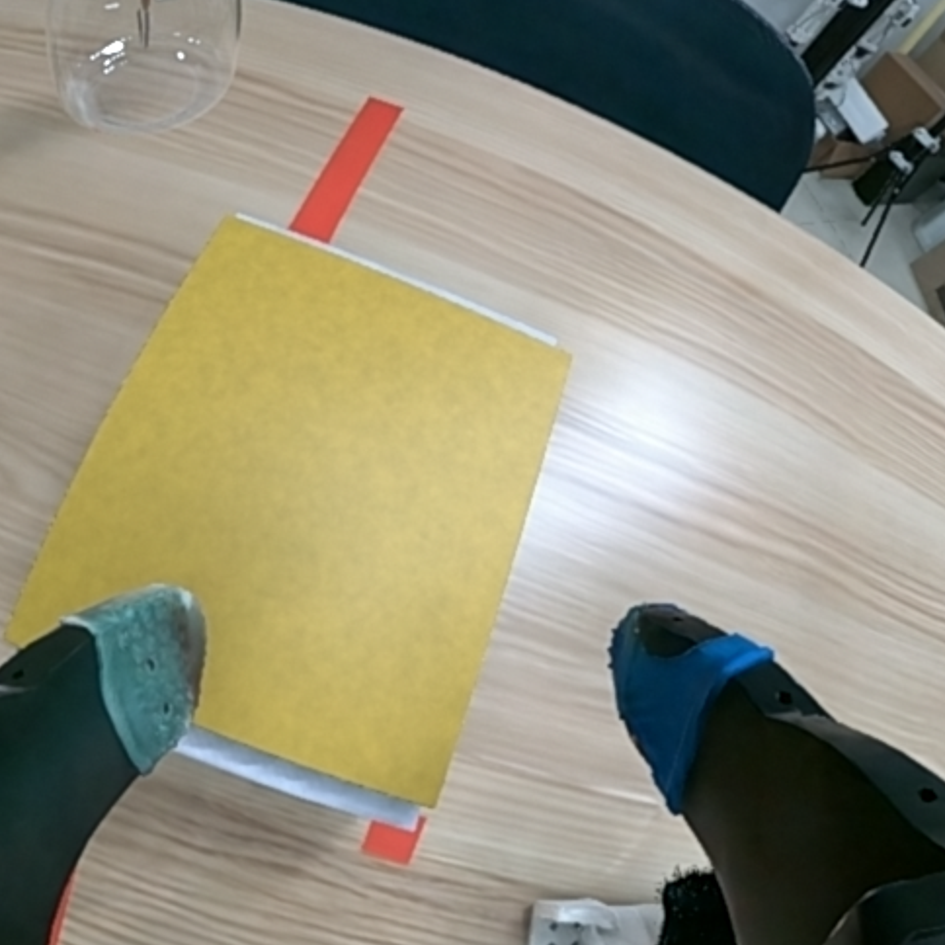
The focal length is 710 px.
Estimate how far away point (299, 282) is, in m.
0.192
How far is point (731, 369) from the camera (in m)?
0.344
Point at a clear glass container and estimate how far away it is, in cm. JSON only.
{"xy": [172, 0], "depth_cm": 22.0}
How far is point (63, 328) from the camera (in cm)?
25.8
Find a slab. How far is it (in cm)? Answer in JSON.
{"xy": [315, 516], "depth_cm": 17.6}
